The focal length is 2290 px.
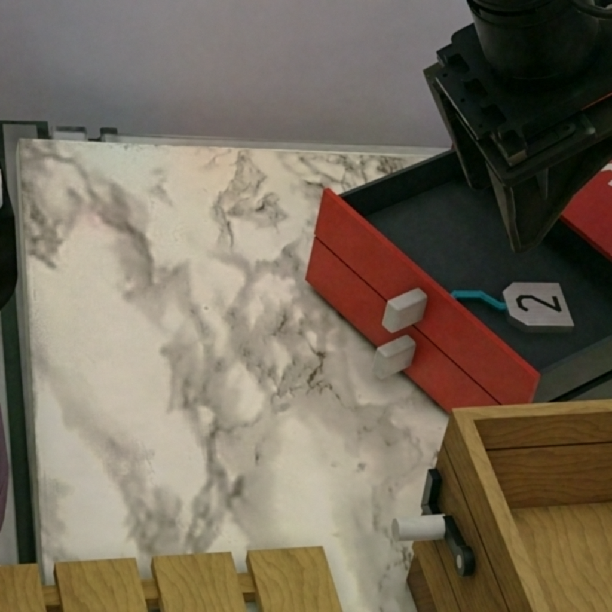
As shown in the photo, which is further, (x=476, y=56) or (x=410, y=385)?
(x=410, y=385)

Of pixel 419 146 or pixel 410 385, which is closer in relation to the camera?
pixel 410 385

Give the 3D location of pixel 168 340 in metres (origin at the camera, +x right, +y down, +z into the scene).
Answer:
(-0.074, 0.018, 1.228)

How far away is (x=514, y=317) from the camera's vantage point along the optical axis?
3.980ft

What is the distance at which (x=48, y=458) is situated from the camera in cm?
114.8

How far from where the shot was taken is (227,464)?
1.166m

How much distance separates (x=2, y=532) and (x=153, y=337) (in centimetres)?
15.2

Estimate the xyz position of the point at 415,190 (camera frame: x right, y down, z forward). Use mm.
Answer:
(62, -65, 1283)

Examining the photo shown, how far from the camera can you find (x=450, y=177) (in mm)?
1299

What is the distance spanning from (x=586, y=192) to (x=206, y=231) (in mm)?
216

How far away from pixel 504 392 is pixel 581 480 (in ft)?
0.283

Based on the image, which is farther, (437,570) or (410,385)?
(410,385)

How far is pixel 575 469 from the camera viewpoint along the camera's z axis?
1.093 meters

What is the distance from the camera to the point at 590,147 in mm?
1124

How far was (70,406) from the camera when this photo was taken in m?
1.178

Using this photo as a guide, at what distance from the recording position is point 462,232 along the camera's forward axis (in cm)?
126.9

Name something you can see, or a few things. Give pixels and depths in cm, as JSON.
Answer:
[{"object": "tag", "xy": [517, 297], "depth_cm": 122.5}]

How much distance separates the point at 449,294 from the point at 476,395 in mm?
55
